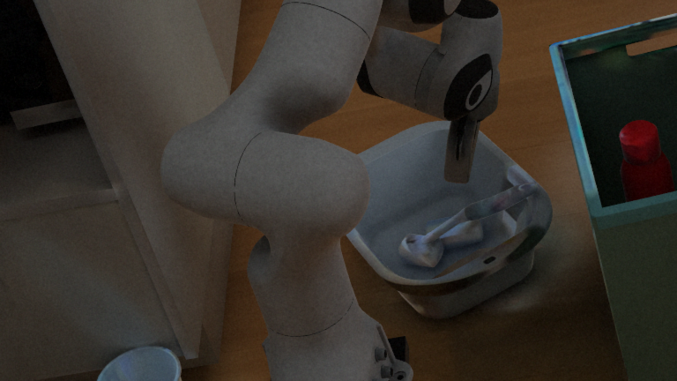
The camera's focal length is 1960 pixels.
How much distance separates the camera from the dish brush @ <428, 244> in metres?
3.04m

whats closer to the camera point <293, 310> or point <130, 366>
point <293, 310>

What's the spatial distance between the dish brush @ <428, 244> and point <648, 375> in metres?
0.49m

What depth would a depth sensor at the camera report for point <356, 12> in metres?
2.20m

Depth of point <606, 72> from the viewer in metres?
2.81m

I'm wondering how far point <606, 72> is from point <130, 366>. I need it in metres.
0.81m

How much is the distance from point <293, 310> to point <356, 12> in metres?
0.34m

